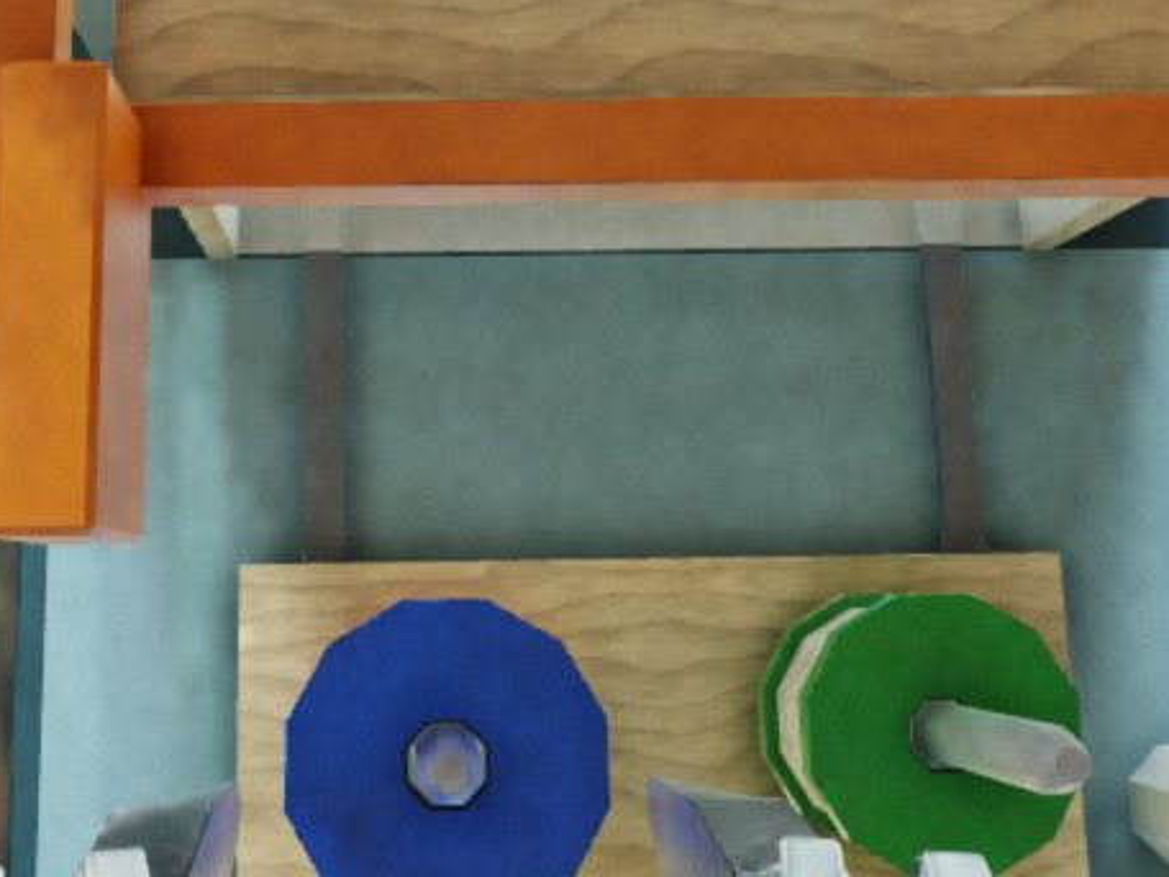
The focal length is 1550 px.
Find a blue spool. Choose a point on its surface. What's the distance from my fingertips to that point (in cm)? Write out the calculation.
Where the fingertips would meet: pixel (443, 796), depth ≈ 22.7 cm
Blue spool: pixel (380, 706), depth ≈ 22.1 cm
Ahead = object depth - fingertip depth = 22.1 - 22.7 = -0.6 cm
Right of the fingertips ≈ -0.9 cm
Down from the fingertips ≈ -1.5 cm
Total distance = sqrt(ahead^2 + right^2 + down^2) = sqrt((-0.6)^2 + (-0.9)^2 + (-1.5)^2) = 1.8 cm
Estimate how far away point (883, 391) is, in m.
0.317
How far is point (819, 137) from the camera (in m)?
0.193
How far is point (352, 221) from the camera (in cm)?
32.2
